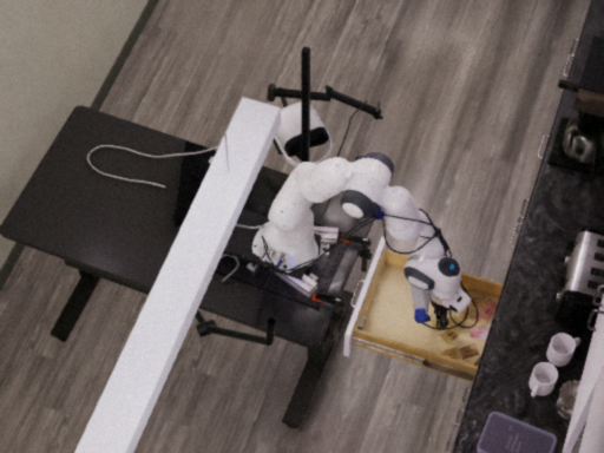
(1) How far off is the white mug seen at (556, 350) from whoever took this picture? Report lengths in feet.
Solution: 13.3 feet
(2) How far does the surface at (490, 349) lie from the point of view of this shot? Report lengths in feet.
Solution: 13.3 feet
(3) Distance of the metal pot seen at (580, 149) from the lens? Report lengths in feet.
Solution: 14.3 feet
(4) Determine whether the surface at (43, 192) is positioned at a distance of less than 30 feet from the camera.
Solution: Yes
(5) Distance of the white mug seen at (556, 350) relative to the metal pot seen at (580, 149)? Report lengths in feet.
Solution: 2.4 feet
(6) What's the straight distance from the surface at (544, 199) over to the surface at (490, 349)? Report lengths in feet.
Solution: 2.0 feet
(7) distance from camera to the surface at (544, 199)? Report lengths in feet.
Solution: 14.3 feet
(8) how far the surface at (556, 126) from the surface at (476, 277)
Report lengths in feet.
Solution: 2.2 feet
